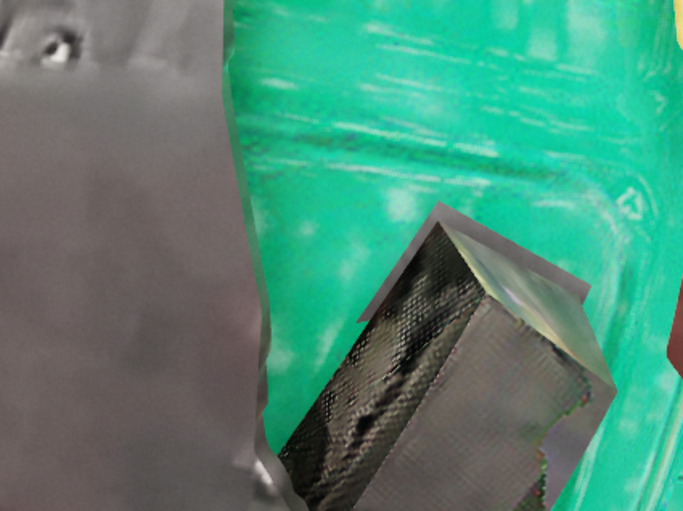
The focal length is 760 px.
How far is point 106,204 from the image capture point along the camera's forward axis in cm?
13.9

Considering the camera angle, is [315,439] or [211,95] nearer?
[211,95]

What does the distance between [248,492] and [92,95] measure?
84 mm

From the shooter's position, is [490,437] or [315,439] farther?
[315,439]

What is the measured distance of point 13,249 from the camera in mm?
135

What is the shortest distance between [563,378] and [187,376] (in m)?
0.080

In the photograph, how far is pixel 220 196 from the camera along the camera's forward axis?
0.468 ft

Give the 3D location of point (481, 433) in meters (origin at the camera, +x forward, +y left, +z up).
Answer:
(0.163, -0.031, -0.039)

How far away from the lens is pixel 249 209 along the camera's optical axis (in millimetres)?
150

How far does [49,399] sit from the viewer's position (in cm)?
14.1

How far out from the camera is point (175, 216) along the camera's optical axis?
14.1cm

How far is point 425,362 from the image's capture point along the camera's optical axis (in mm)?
165

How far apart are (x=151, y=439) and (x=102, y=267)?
0.036m

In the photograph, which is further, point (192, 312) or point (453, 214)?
point (453, 214)

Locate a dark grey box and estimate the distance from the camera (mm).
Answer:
(457, 327), 161 mm

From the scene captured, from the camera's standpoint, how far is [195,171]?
0.464 ft

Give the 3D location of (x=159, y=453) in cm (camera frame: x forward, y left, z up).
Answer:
(14.6, 3.6, -4.0)
